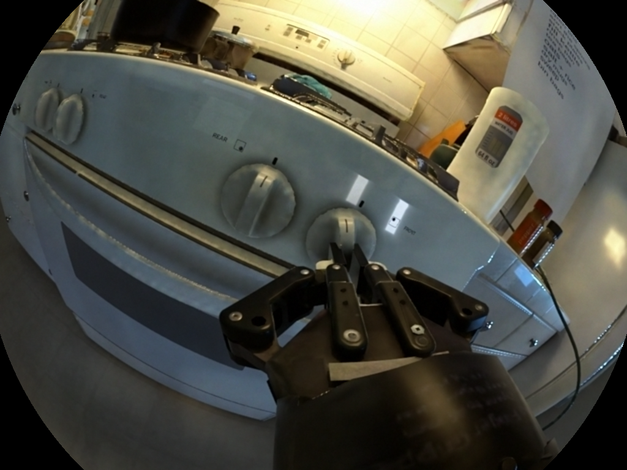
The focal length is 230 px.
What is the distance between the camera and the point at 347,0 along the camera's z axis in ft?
1.547

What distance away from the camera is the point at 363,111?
24.40 inches

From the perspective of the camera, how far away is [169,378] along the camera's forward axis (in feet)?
1.578

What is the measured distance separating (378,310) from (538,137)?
369mm

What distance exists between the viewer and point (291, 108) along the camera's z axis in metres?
0.149

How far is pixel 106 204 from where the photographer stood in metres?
0.184

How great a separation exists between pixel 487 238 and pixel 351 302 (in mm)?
200

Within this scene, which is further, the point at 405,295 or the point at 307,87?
the point at 307,87

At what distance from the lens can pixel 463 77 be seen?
57.3 cm

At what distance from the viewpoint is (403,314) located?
0.082 metres

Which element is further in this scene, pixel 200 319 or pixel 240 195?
pixel 200 319

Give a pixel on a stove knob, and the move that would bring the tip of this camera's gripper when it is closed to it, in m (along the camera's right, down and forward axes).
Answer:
[76,134], offset (-0.277, -0.122, -0.045)

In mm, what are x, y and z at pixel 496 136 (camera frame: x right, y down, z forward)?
(263, -141, 228)

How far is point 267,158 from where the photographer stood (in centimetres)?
16.2

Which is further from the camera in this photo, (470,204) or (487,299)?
(487,299)

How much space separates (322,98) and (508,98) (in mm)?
280

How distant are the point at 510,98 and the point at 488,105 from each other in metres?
0.043

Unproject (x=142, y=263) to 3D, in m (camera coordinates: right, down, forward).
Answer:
(-0.148, 0.025, 0.157)
